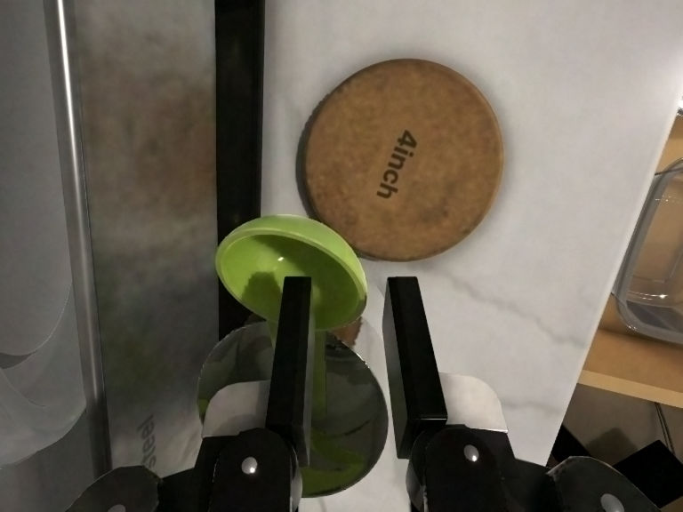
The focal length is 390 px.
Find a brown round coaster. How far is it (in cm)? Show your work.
Pixel: (411, 132)
Opposite edges: (330, 93), (478, 224)
Apparent span = √((478 - 330)² + (224 - 93)²) = 198 px
True span ≈ 9.8 cm
Depth = focal length × true span / apparent span = 390 × 9.8 / 198 = 19.3 cm
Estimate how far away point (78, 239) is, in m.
0.091
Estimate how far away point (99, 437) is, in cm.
10.3
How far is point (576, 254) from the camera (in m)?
0.197
